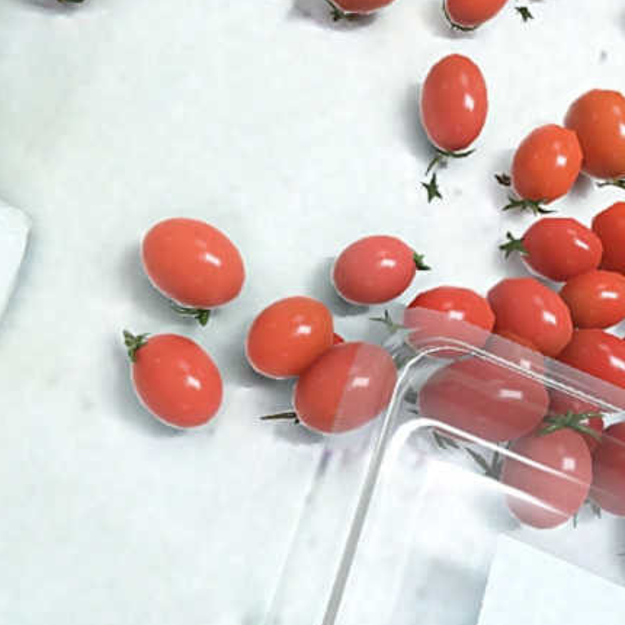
* **depth of pixel <10, 497>:** 14.1 cm.
* **distance pixel <202, 90> to the cherry tomato @ <310, 333>:** 10.6 cm.
* **sensor-to-pixel <202, 90> distance:** 19.7 cm.
* **measured depth of pixel <205, 420>:** 14.4 cm.
* **the cherry tomato @ <310, 333> distance from lens:** 15.2 cm.
